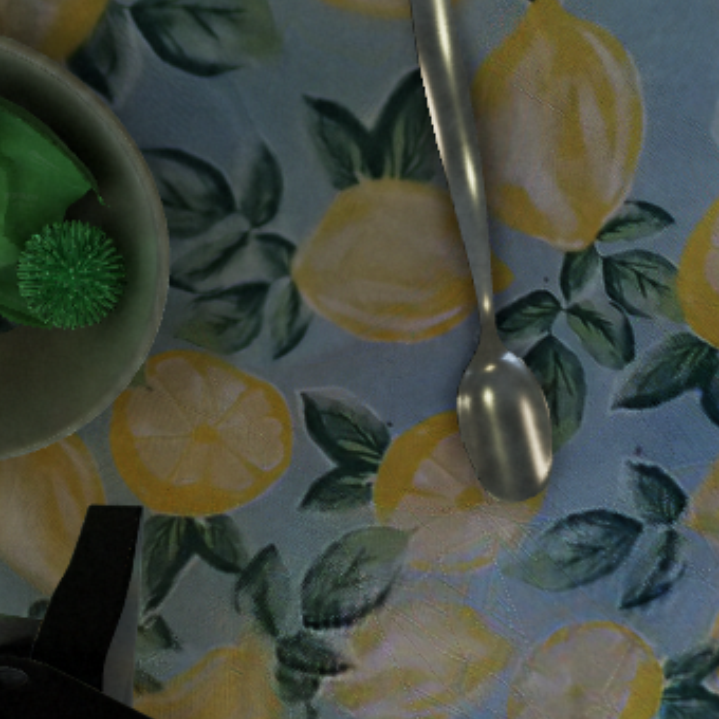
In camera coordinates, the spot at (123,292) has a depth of 42 centimetres.
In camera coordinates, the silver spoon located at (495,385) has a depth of 49 centimetres.
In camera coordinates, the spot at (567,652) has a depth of 54 centimetres.
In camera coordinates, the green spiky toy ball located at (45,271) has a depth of 41 centimetres.
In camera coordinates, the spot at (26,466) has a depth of 46 centimetres.
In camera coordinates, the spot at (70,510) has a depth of 48 centimetres.
